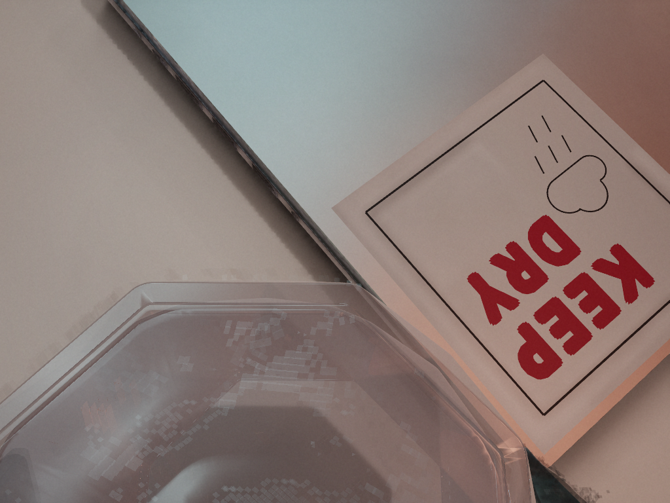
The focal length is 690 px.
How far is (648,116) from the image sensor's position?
0.725 feet

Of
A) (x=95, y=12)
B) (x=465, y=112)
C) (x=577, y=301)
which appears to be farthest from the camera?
(x=95, y=12)

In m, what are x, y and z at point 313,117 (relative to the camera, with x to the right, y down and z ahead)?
(-0.007, -0.042, 0.217)

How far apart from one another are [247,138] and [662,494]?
0.537ft

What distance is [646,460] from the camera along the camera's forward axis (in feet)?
0.677

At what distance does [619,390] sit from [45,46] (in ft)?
0.734

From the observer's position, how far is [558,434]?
186 mm

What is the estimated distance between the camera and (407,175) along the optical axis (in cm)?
21.1

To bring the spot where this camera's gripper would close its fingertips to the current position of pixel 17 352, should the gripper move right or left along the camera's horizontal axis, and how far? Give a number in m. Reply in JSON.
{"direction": "left", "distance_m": 0.088}

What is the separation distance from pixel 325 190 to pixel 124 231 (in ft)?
0.229

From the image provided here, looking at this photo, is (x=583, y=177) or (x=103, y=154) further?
(x=103, y=154)

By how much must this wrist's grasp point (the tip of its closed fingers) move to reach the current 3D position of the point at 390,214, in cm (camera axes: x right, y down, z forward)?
(2.7, -4.6, 10.0)

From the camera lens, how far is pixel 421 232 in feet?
0.672

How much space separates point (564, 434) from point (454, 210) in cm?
7.0

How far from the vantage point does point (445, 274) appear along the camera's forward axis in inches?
7.89

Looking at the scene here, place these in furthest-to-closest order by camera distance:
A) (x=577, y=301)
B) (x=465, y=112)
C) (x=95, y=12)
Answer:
(x=95, y=12), (x=465, y=112), (x=577, y=301)

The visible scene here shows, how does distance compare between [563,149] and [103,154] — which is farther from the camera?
[103,154]

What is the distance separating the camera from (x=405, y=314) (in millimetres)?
196

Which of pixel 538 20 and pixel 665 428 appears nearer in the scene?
pixel 665 428

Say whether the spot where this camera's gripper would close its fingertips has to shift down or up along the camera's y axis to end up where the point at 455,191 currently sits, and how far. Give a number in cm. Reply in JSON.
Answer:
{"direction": "up", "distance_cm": 5.3}

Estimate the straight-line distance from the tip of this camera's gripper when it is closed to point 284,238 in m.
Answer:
0.127

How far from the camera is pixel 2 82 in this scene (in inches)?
9.63

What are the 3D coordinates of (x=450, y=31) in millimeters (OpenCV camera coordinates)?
(39, -73, 230)

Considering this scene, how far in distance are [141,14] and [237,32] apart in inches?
1.30

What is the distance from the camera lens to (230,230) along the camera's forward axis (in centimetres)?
22.8

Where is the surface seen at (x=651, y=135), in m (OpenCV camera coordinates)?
(0.100, -0.037, 0.219)

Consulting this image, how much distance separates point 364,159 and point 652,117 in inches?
3.71
